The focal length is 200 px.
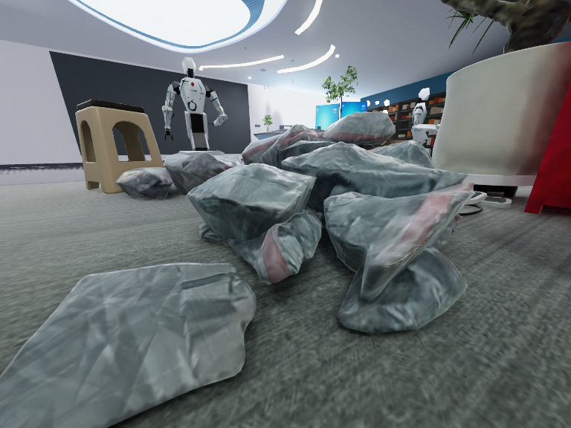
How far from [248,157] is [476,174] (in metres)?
0.916

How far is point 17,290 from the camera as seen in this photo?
0.298m

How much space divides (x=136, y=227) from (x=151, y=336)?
0.477 m

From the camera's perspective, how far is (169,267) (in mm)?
324

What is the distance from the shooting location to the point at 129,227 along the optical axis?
55.3 cm

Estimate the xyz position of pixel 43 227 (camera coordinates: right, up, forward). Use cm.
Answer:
(-70.1, -4.0, 56.8)

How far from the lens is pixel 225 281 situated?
24.6 cm

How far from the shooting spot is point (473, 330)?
218mm

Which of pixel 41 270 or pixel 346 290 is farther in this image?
pixel 41 270

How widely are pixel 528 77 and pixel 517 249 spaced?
2.148 feet

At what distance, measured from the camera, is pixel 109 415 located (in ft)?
0.457

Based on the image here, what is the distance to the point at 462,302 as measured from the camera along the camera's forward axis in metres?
0.258

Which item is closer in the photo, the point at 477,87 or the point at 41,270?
the point at 41,270

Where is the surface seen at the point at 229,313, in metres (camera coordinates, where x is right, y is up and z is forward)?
(-0.059, -0.105, 0.205)

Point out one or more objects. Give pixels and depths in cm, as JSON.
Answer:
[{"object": "plastic bag", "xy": [434, 283], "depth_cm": 22.0}]

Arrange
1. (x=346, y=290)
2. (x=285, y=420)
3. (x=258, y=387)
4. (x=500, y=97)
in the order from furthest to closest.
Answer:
(x=500, y=97)
(x=346, y=290)
(x=258, y=387)
(x=285, y=420)

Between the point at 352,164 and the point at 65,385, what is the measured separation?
1.480 ft

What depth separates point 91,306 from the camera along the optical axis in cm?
23.8
